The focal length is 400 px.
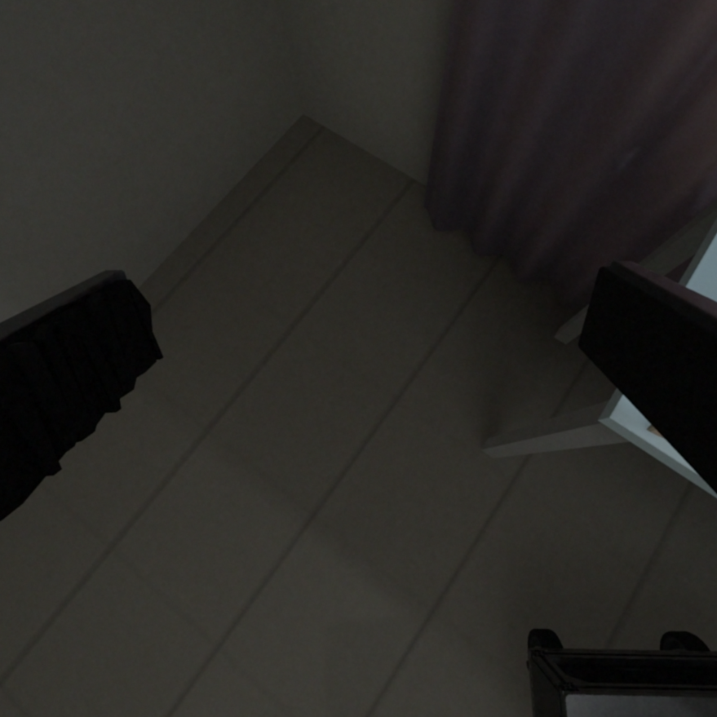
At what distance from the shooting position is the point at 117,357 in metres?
0.078

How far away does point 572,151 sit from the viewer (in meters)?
0.830

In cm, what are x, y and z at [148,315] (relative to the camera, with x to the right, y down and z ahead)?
(-4.7, -1.0, 9.2)

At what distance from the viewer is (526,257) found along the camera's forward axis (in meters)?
1.135

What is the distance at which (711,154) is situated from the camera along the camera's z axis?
638 millimetres

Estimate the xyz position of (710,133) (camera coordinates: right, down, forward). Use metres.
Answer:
(0.578, -0.368, 0.633)

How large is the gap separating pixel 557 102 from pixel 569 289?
0.545m

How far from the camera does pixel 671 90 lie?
60.4 centimetres

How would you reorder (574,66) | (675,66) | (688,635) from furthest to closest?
(688,635) > (574,66) > (675,66)

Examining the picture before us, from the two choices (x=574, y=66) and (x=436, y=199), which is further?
(x=436, y=199)

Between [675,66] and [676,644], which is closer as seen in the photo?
[675,66]

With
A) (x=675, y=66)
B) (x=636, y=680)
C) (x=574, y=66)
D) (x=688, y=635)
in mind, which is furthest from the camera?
(x=688, y=635)

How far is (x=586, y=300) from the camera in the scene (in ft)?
3.738

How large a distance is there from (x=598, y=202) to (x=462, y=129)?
34.5cm

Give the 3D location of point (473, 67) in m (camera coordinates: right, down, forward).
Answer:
(0.227, -0.566, 0.773)

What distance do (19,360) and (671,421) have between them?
0.098m

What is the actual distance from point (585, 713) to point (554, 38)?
1.092 m

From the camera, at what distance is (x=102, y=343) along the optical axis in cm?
7.5

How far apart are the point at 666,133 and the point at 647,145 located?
31mm

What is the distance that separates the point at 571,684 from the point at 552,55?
1.060m

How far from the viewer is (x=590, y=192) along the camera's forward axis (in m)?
0.831

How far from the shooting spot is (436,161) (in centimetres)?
110.5

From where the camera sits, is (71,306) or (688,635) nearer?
(71,306)
